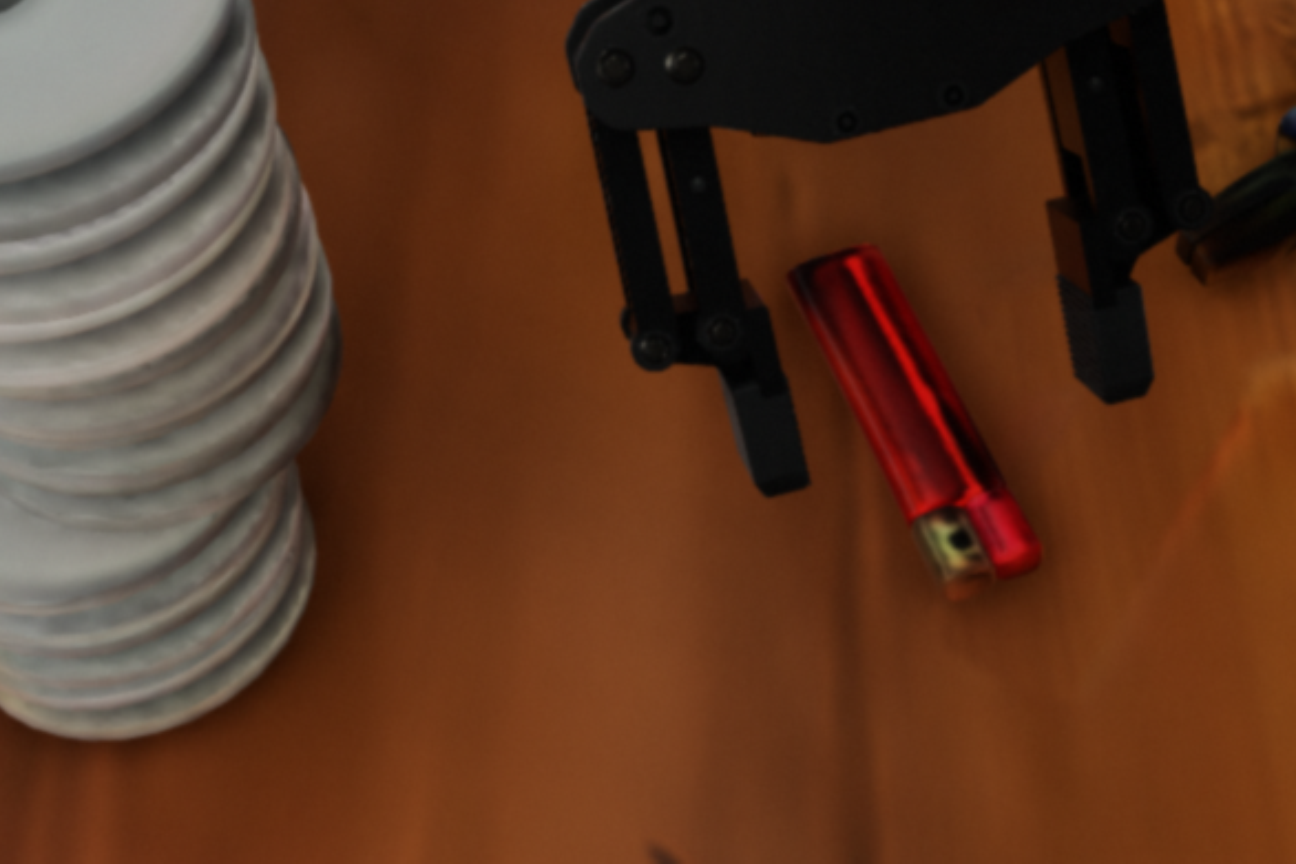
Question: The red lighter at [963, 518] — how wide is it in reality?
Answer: 2.1 centimetres.

